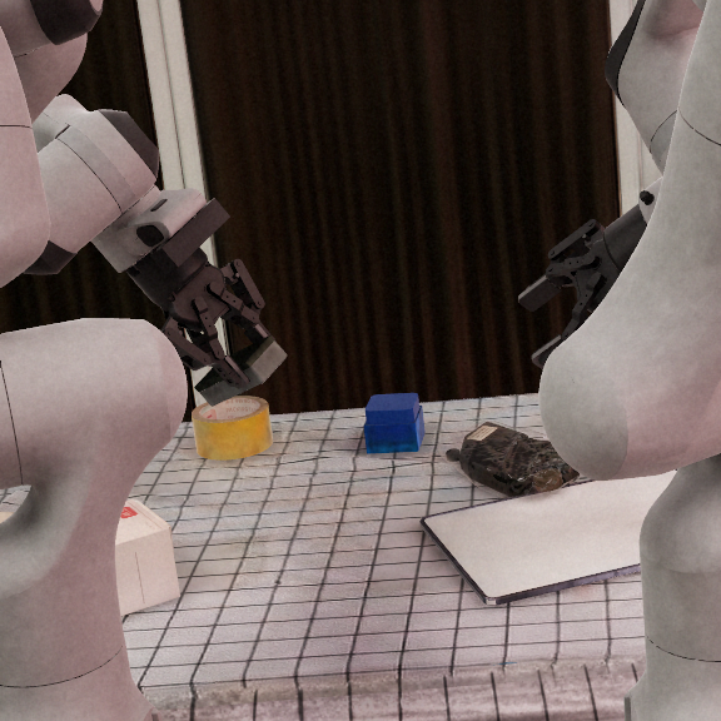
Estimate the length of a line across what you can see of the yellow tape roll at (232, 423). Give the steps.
Physical size: about 9.3 cm
Edges: (194, 433), (270, 422)
Size in the image = sqrt((270 - 194)^2 + (433 - 422)^2) = 77 px
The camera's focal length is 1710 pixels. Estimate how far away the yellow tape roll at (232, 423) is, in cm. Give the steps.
Distance from the camera = focal length * physical size / size in the image = 1710 * 9.3 / 77 = 206.5 cm
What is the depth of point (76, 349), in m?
1.196
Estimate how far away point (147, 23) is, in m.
2.385
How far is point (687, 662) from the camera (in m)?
1.187
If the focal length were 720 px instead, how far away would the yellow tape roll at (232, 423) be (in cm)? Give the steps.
Distance from the camera = focal length * physical size / size in the image = 720 * 9.3 / 77 = 87.0 cm
